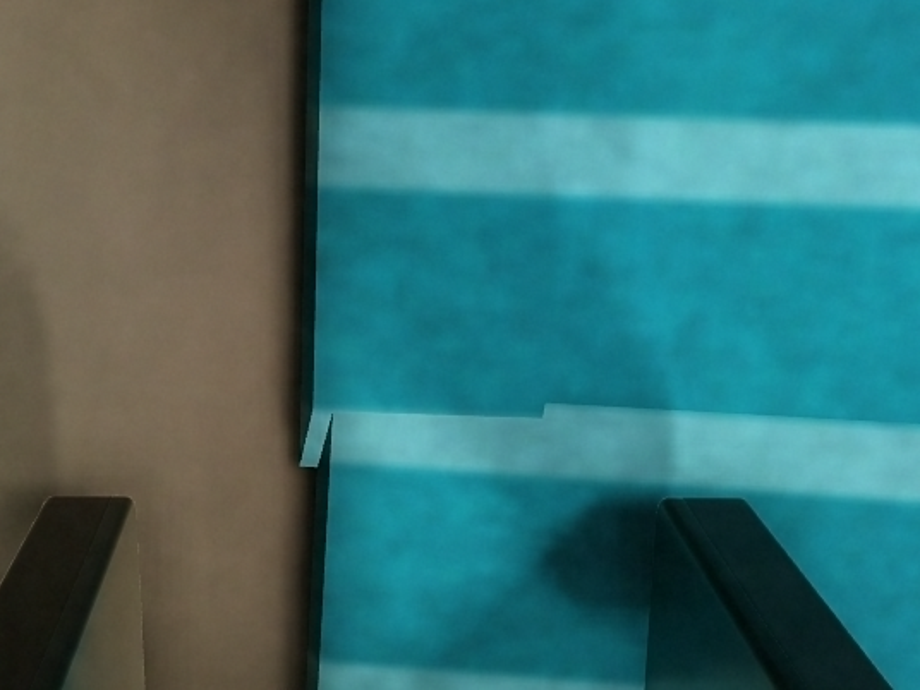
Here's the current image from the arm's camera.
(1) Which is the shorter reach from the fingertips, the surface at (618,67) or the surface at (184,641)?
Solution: The surface at (184,641).
